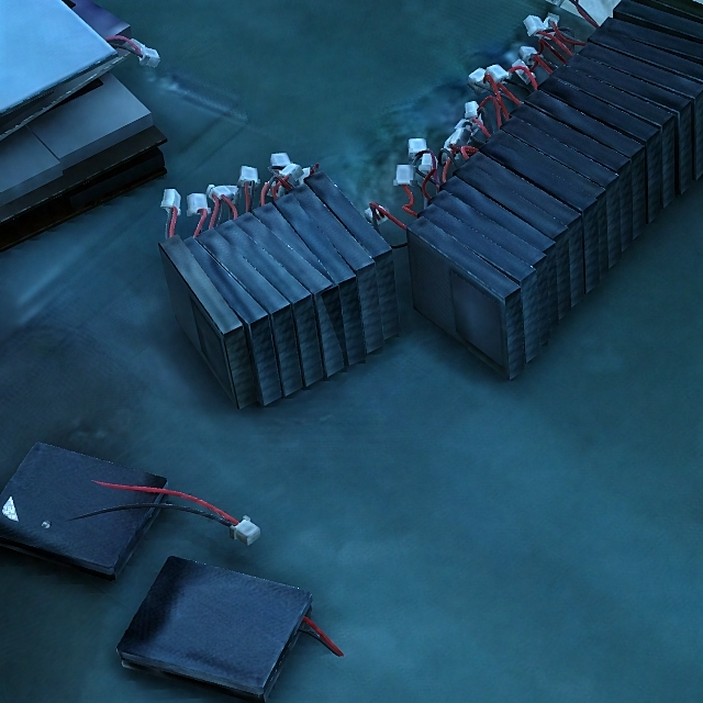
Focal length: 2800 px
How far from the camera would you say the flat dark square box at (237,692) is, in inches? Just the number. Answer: 21.1
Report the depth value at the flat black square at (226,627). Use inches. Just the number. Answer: 21.4
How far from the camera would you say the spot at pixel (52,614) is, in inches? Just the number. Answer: 22.0
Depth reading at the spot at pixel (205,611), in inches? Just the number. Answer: 21.6
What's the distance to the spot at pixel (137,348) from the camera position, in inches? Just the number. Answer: 24.0
